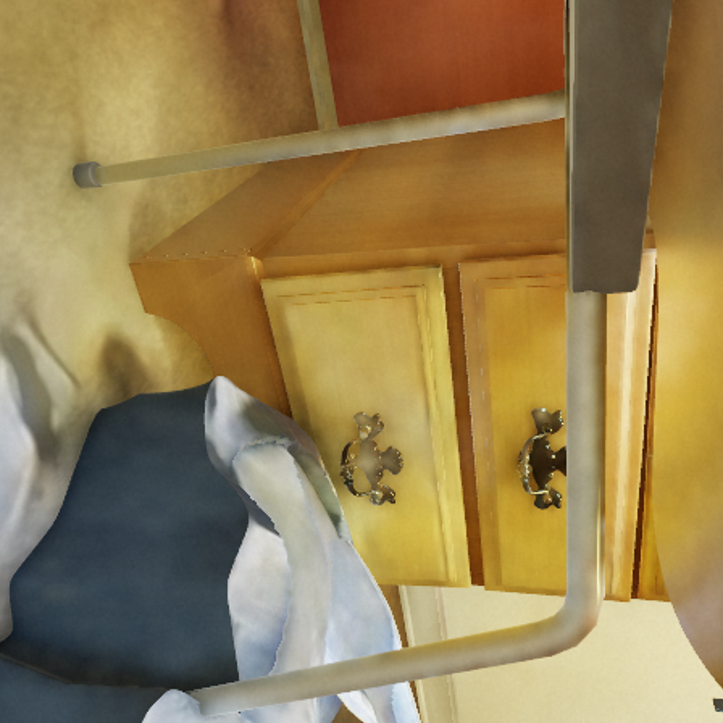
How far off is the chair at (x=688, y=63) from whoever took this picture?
14.8 inches
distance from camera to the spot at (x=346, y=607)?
21.1 inches
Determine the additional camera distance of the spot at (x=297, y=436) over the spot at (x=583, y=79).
15.4 inches
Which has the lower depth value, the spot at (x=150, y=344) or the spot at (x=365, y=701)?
the spot at (x=365, y=701)
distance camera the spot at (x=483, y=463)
23.6 inches
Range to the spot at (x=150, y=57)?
24.8 inches
